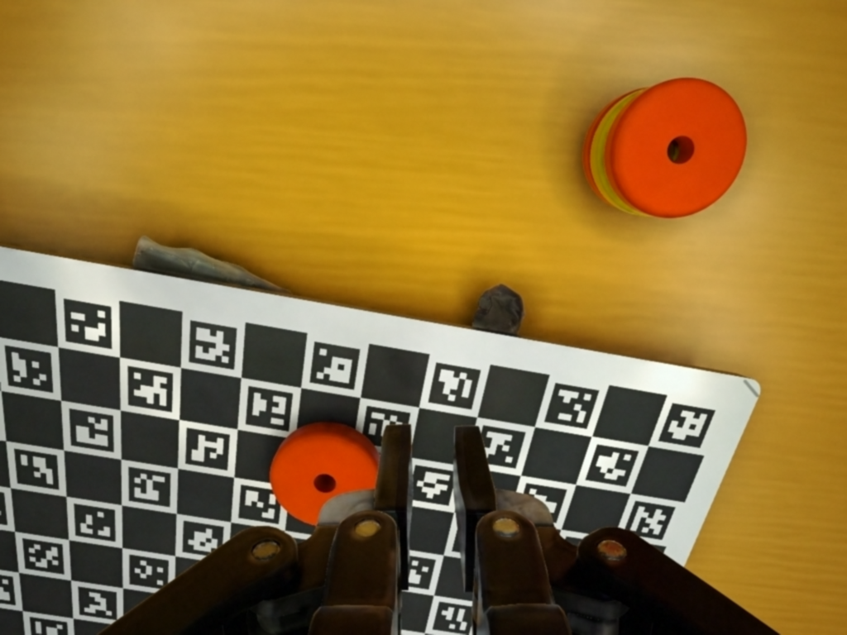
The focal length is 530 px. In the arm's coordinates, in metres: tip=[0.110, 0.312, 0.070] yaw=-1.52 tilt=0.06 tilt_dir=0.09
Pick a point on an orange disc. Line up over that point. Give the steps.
Orange disc: pixel (637, 160)
Going straight down, the gripper lands at: (430, 407)
Gap right in the picture: about 0.057 m
Gap up in the picture: about 0.079 m
Picture right, in the arm's axes = (cos(yaw), sin(yaw)) = (cos(-1.52), sin(-1.52)) = (0.051, -0.999)
Picture up, in the arm's axes = (-sin(yaw), cos(yaw)) = (0.999, 0.051)
Move = gap right * picture right + gap up * picture up = 0.057 * (0.051, -0.999) + 0.079 * (0.999, 0.051) = (0.082, -0.053) m
Goal = tip + move = (0.110, 0.312) + (0.082, -0.053) = (0.192, 0.259) m
Distance to move = sqrt(0.082^2 + (-0.053)^2) = 0.098 m
Lined up before the move (within 0.02 m)? 0.098 >= 0.02, so no
